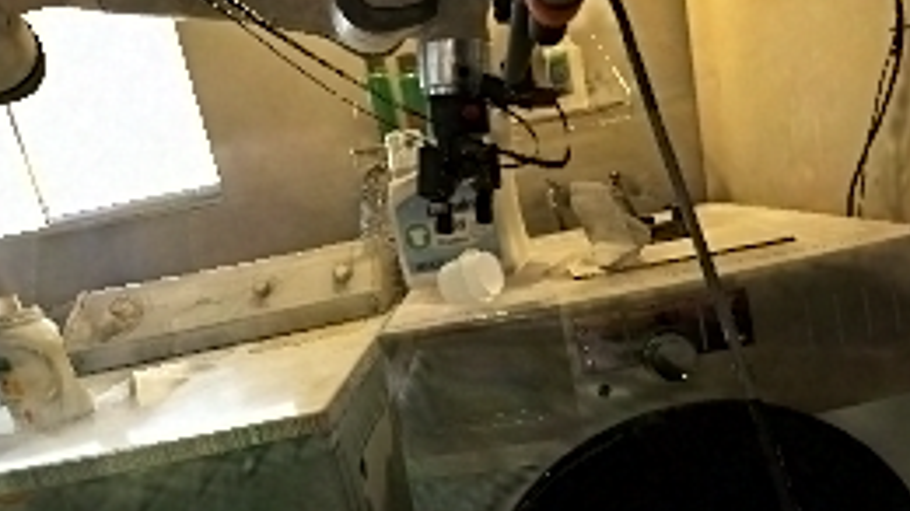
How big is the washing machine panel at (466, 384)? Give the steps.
Physical size ≈ 21.8 cm
Edge pixels: (391, 398), (569, 365)
Size in the image = √((569 − 391)² + (398 − 365)²) = 181 px
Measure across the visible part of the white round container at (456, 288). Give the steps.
Physical size ≈ 8.9 cm
Edge pixels: (437, 276), (504, 276)
Size in the image = 504 − 437 = 67 px
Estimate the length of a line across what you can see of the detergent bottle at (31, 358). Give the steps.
Physical size ≈ 23.4 cm
Edge pixels: (6, 294), (59, 426)
Size in the image = √((59 − 6)² + (426 − 294)²) = 142 px
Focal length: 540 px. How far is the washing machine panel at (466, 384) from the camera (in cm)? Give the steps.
Distance from the camera = focal length × physical size / size in the image = 540 × 21.8 / 181 = 65.0 cm
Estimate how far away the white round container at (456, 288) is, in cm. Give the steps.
Distance from the camera = focal length × physical size / size in the image = 540 × 8.9 / 67 = 71.7 cm
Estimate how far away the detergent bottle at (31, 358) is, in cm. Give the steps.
Distance from the camera = focal length × physical size / size in the image = 540 × 23.4 / 142 = 89.0 cm
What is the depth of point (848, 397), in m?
0.638
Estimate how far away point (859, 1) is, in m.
0.853
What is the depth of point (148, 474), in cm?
68.6
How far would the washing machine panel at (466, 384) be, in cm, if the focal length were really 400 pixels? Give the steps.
Distance from the camera = focal length × physical size / size in the image = 400 × 21.8 / 181 = 48.2 cm
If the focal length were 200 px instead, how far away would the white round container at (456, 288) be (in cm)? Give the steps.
Distance from the camera = focal length × physical size / size in the image = 200 × 8.9 / 67 = 26.6 cm
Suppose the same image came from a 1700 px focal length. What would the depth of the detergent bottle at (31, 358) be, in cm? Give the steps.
Distance from the camera = focal length × physical size / size in the image = 1700 × 23.4 / 142 = 280.1 cm
